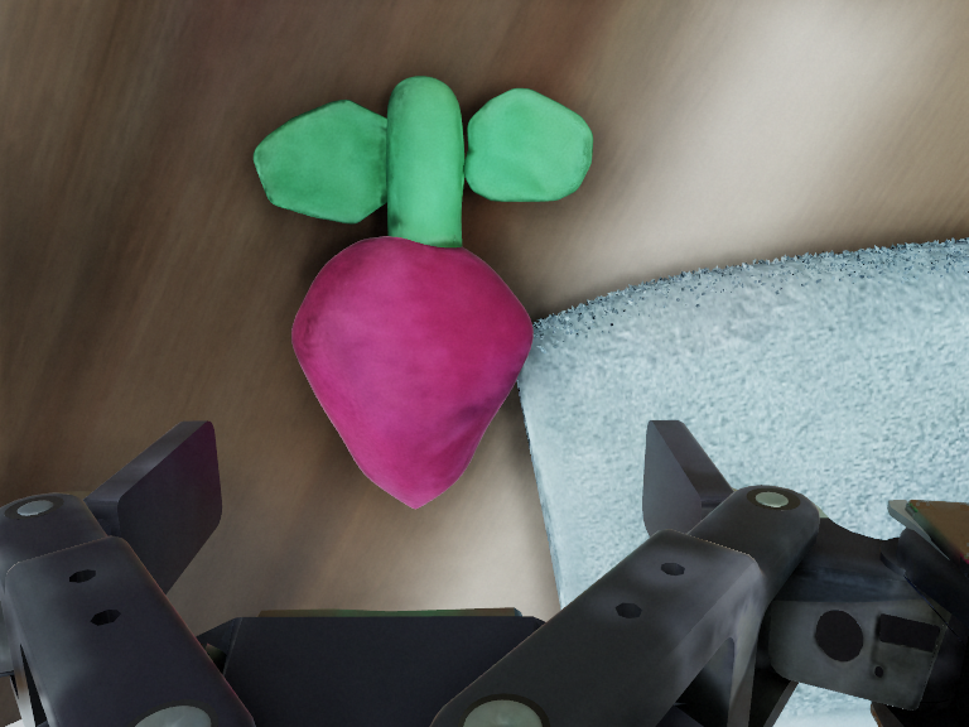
> Gripper-frame vertical error to point (809,221), in m? Number only. Positive means down.
-0.043
> Before grasping point (71,434), should you move the gripper right? Yes or no?
No.
> Forward gap along the tool axis between gripper tips and the pink plush radish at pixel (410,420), in m? Number only.
0.026
> fingers to point (861,437) how far
Give it in m. Number only.
0.124
> Q: lateral offset of the pink plush radish from the end effector's fingertips. Give it in m. Number only. Count right as positive.
-0.009
> Operator question: is point (809,221) to the gripper's left in this view? Yes or no?
No.
> Project the fingertip-to-point (809,221) vector onto the approach axis: how long is it, in m? Number only.
0.067
